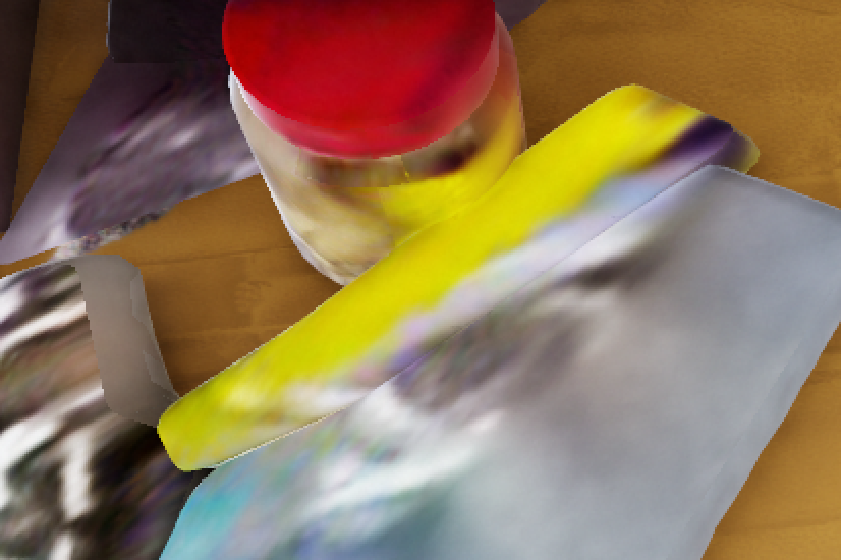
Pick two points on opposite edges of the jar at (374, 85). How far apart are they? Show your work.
Physical size ≈ 11.8 cm
Edge pixels: (248, 143), (504, 26)
Size in pixels = √((504 - 248)² + (143 - 26)²) = 281 px
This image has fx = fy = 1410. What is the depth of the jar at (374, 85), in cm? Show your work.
Distance from the camera = focal length × physical size / size in pixels = 1410 × 11.8 / 281 = 59.2 cm
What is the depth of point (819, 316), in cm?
60.1
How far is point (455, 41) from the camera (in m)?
0.57
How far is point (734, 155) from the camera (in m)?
0.65
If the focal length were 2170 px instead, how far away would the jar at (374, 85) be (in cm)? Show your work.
Distance from the camera = focal length × physical size / size in pixels = 2170 × 11.8 / 281 = 91.1 cm
